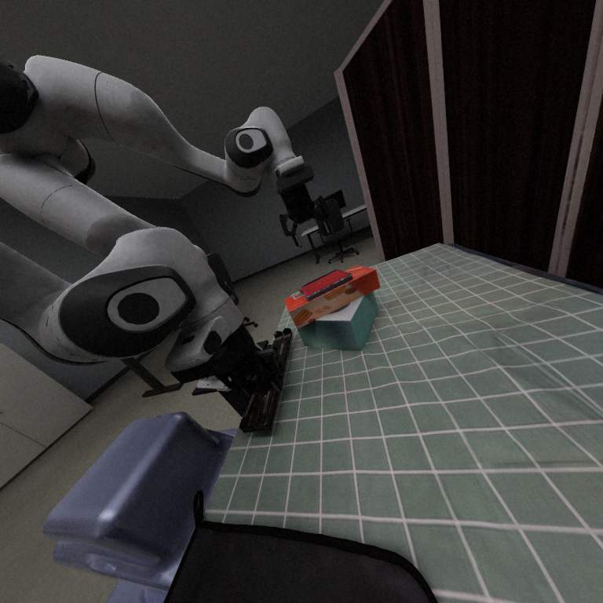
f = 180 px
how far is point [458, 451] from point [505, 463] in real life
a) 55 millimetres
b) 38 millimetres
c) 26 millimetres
b
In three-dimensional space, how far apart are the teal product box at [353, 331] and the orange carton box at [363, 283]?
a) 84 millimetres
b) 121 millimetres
b
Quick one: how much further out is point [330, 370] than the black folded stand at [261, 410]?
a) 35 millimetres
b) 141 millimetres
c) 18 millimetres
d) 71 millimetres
d
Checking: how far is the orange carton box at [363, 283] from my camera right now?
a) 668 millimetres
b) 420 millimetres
b
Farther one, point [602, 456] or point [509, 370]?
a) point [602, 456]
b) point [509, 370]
b
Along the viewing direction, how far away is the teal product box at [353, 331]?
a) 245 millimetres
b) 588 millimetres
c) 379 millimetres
c
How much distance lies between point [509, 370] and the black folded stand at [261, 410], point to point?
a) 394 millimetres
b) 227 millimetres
a
